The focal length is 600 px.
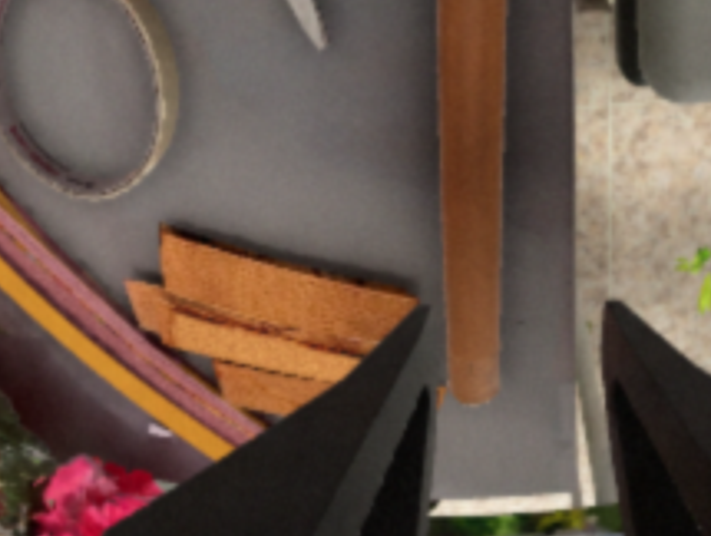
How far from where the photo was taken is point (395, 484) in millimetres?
98

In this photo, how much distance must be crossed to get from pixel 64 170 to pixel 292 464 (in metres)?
0.18

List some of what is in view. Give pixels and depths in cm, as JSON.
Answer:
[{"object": "orange-brown flat scrap", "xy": [338, 309], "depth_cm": 20.5}, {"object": "brown stick", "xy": [474, 256], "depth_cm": 17.1}]

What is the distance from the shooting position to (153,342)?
244mm

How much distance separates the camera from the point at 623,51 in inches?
19.61

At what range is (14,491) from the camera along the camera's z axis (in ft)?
0.82

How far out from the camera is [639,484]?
87mm

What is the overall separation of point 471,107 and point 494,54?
1.5cm

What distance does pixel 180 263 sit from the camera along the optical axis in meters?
0.21

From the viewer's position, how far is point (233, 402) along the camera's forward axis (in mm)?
248

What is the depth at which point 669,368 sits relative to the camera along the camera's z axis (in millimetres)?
72

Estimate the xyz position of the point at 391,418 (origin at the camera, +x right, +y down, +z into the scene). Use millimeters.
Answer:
(4, 20, 78)

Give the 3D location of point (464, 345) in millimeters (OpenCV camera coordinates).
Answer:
(34, 25, 193)
